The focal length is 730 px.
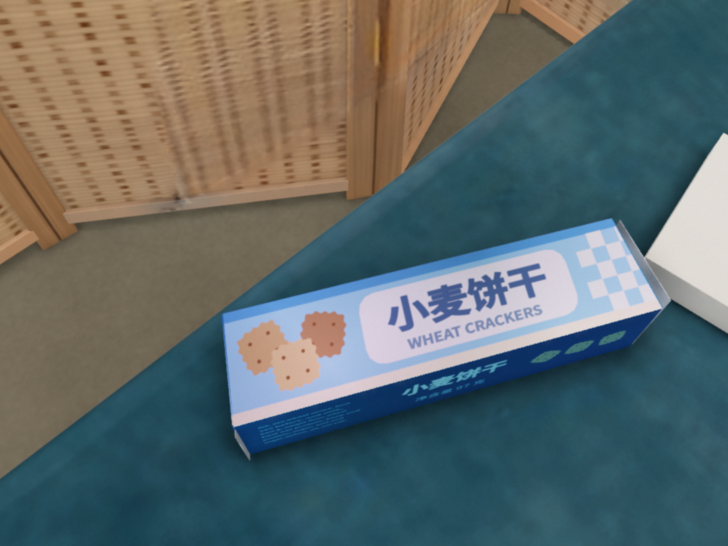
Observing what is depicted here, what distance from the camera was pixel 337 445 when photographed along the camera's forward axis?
36.8 centimetres

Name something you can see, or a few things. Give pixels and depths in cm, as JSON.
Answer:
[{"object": "blue cracker box", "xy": [581, 282], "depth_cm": 35.6}]

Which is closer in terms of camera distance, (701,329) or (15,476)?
(15,476)

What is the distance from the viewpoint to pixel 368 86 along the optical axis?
1.05 metres

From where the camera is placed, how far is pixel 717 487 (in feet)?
1.18

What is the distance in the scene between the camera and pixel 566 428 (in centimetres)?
37.3

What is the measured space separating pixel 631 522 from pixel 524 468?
2.21 inches

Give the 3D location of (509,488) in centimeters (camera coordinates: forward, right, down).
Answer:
(35.8, 7.2, 10.6)

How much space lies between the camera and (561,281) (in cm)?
35.6

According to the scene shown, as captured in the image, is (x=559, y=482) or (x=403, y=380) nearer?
(x=403, y=380)

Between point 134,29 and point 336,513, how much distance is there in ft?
2.45

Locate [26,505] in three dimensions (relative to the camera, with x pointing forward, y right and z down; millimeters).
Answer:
(354, -158, 109)

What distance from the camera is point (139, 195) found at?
121.5 cm

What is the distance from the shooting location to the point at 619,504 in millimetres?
355

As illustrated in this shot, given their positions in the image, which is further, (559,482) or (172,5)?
(172,5)

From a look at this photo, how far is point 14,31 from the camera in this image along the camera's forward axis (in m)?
0.89

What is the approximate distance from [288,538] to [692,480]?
0.20 metres

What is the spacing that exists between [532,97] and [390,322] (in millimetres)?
216
